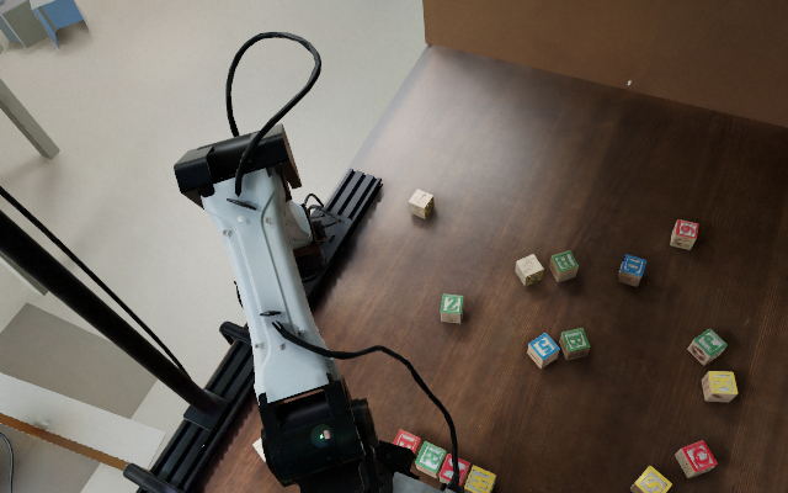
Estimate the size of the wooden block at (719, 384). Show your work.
Real size ≈ 3.8 cm
Endpoints: (719, 371), (719, 401)
Apparent size = 401 - 371 = 30 px
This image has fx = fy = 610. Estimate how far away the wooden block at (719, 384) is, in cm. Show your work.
Distance from the camera = focal length · real size / apparent size = 610 · 3.8 / 30 = 77.3 cm
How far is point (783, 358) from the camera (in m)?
0.804
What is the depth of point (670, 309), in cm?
85.8
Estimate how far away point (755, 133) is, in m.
1.010
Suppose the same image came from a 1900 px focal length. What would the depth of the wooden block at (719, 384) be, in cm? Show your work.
Distance from the camera = focal length · real size / apparent size = 1900 · 3.8 / 30 = 240.7 cm
